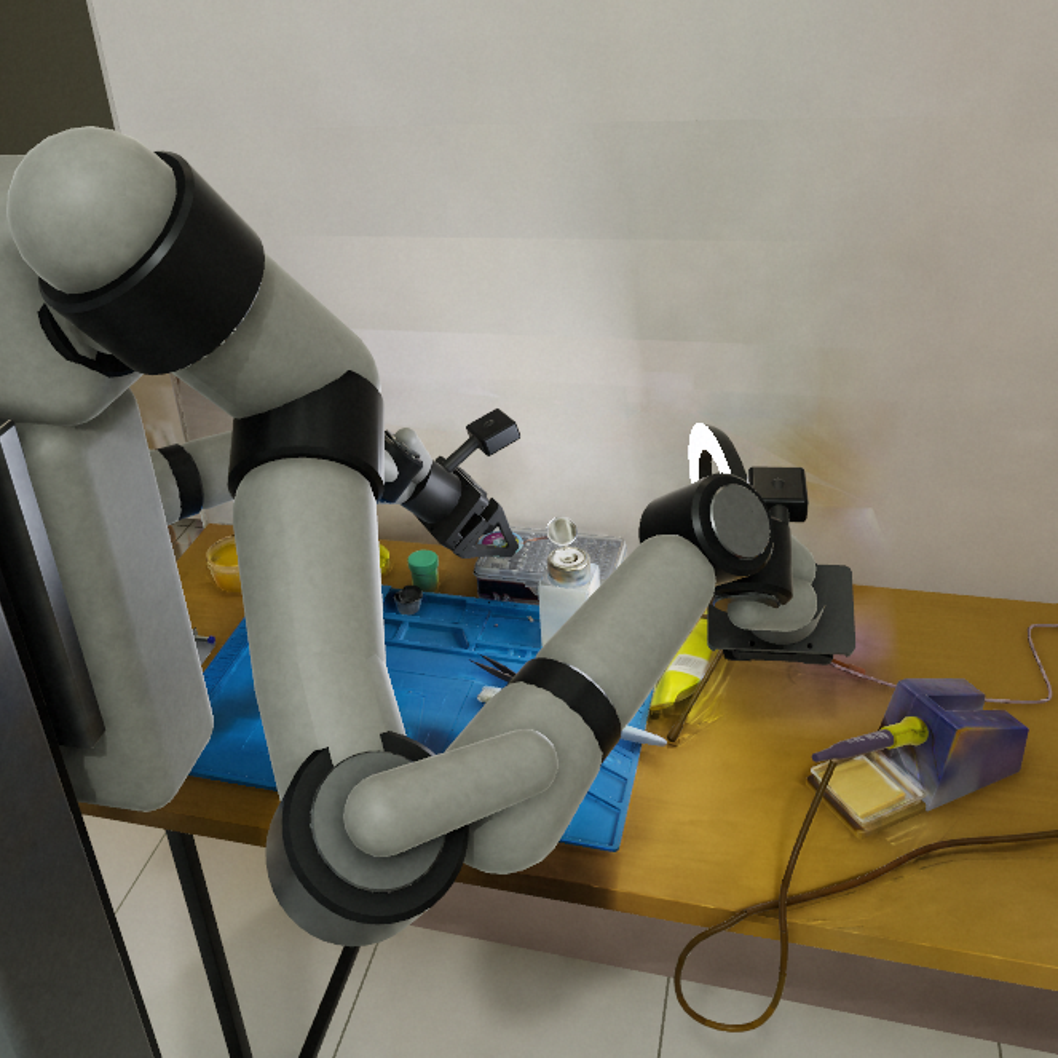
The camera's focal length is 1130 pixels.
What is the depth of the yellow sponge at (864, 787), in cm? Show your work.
Actual size ~ 5.2 cm
Endpoints: (841, 764), (885, 808)
Apparent size = sqrt((885 - 841)**2 + (808 - 764)**2) = 62 px
Depth = focal length * actual size / apparent size = 1130 * 5.2 / 62 = 94.8 cm
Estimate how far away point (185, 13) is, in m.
1.144
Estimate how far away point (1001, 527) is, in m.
1.159
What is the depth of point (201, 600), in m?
1.307
